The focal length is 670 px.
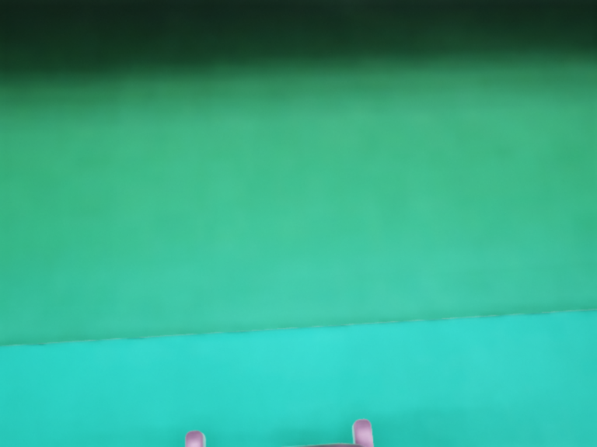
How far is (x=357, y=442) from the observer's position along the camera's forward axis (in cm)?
9.6

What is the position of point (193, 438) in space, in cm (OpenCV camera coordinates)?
(-1.5, 3.1, 9.6)

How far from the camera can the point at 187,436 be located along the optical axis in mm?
96

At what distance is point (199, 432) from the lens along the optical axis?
0.318 feet

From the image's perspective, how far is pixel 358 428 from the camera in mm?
97

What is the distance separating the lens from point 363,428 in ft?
0.317

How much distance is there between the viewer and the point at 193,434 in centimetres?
9.6

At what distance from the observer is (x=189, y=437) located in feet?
0.316

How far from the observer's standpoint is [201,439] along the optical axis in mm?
97

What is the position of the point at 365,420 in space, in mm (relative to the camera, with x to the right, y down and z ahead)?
(10, 29, 98)

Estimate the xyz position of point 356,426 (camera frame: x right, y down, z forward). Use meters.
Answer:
(0.008, 0.029, 0.097)

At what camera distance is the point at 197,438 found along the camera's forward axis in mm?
96
